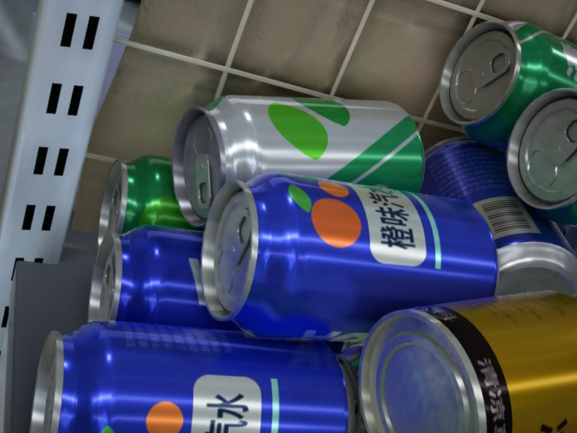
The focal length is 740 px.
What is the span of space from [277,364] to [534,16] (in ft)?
0.860

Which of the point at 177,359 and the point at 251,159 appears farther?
the point at 251,159

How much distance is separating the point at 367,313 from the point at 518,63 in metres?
0.159

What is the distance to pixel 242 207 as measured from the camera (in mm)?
289

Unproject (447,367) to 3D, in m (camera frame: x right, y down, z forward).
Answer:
(0.052, 0.049, 0.242)

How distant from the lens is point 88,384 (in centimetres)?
24.7

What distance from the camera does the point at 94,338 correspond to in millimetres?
260

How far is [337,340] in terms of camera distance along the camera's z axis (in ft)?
0.983

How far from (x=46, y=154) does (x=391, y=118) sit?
0.165m

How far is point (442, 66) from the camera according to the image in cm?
42.5

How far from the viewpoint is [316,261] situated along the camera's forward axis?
10.57 inches

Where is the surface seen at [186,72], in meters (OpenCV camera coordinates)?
(-0.054, -0.076, 0.392)

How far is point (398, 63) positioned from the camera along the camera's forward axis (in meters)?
0.418

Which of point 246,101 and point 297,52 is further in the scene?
point 297,52

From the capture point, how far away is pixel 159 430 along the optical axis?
9.84 inches

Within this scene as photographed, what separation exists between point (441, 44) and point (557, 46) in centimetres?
6.6

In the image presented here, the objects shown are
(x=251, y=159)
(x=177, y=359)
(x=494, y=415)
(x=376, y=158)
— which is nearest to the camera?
(x=494, y=415)
